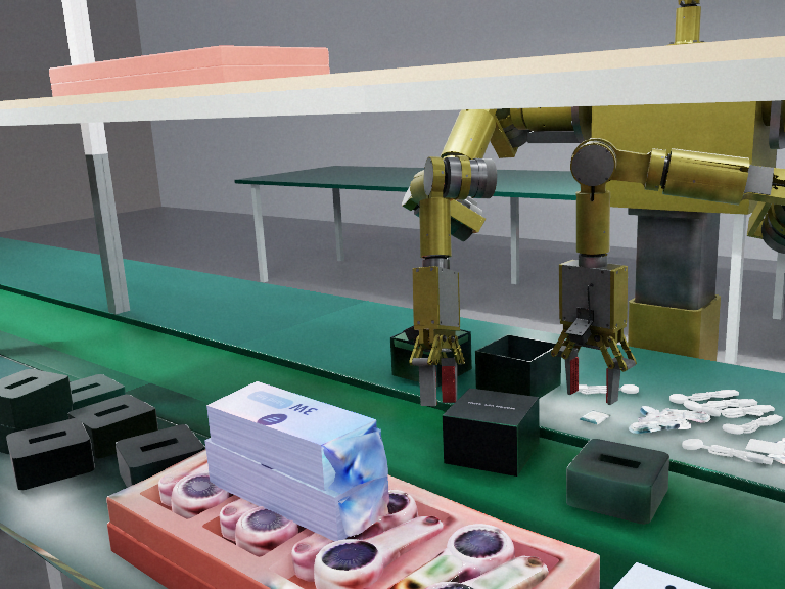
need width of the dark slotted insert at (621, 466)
5.3 inches
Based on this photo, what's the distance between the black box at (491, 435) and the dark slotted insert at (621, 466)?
7.0 inches
